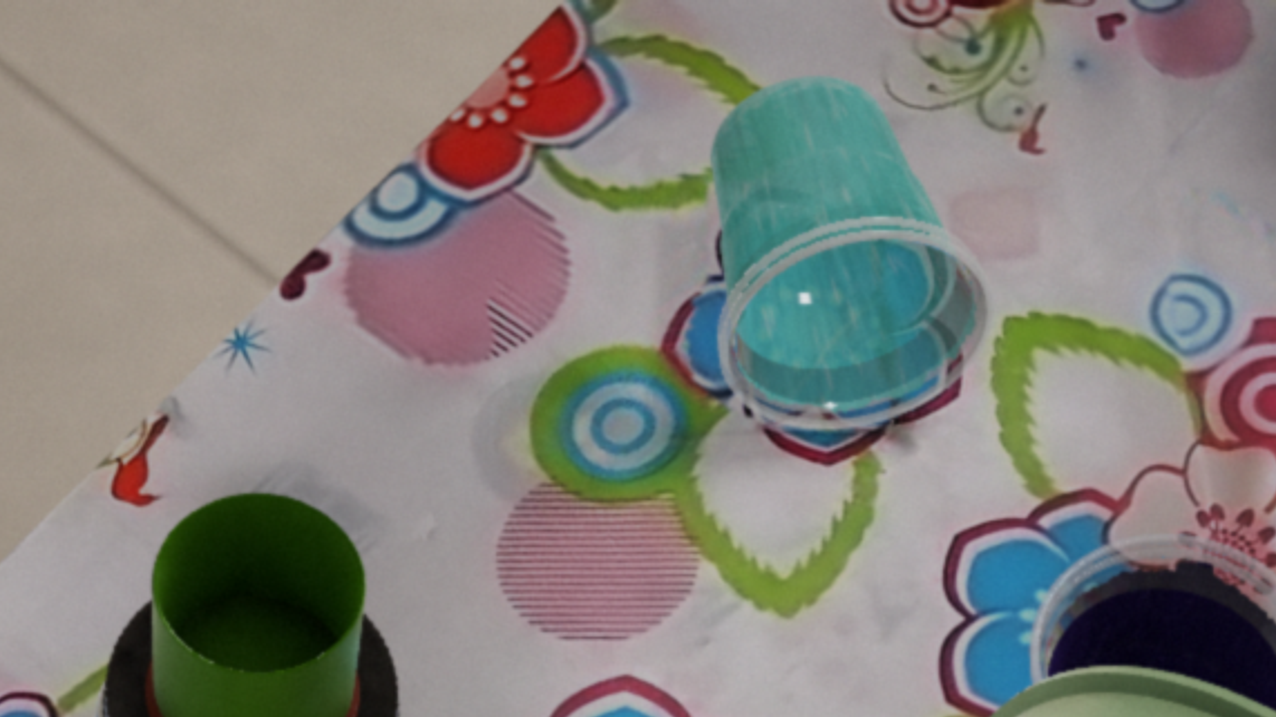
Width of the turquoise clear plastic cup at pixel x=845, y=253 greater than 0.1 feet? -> Yes
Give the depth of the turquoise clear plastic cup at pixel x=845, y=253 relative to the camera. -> 6 feet
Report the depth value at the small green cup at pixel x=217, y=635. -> 5 feet
